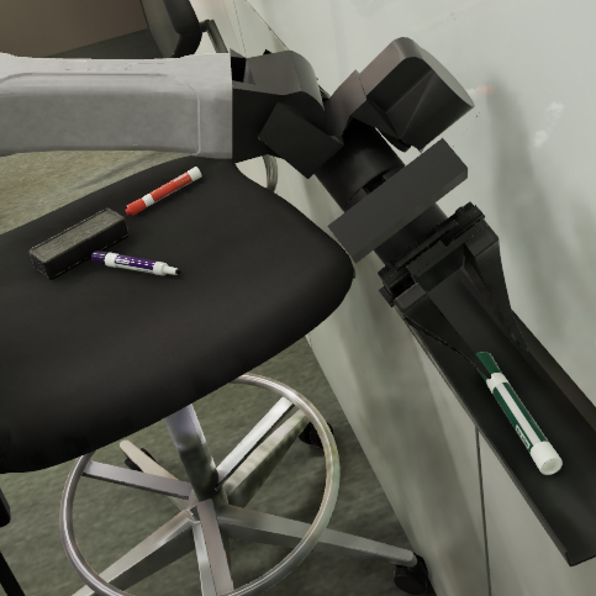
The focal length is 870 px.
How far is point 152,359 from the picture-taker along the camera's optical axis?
1.000 meters

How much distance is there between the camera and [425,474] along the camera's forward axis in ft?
4.259

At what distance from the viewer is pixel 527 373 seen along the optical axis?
2.286ft

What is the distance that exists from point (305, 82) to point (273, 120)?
0.036 metres

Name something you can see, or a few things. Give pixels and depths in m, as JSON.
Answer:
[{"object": "black chair", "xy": [243, 249], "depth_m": 1.109}, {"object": "purple marker", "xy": [122, 262], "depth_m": 1.124}, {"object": "black whiteboard eraser", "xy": [57, 258], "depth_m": 1.132}, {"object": "green marker", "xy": [553, 463], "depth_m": 0.618}]

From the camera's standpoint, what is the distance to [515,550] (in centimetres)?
97.1

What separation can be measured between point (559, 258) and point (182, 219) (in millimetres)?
691

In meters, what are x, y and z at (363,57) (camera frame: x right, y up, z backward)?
(0.069, 0.252, -0.891)

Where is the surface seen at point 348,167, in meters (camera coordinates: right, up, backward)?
(0.036, 0.093, -0.608)

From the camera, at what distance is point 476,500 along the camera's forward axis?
105.7cm

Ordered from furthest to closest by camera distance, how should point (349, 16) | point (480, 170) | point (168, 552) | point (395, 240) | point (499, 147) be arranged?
1. point (168, 552)
2. point (349, 16)
3. point (480, 170)
4. point (499, 147)
5. point (395, 240)

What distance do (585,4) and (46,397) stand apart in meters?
0.725

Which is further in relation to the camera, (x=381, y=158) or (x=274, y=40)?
(x=274, y=40)

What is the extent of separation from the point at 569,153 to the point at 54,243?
0.792 m

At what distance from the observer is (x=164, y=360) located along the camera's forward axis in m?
1.000

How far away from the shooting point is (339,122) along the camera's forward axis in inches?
23.50

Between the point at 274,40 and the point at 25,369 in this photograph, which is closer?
the point at 25,369

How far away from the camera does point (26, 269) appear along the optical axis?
1.173m
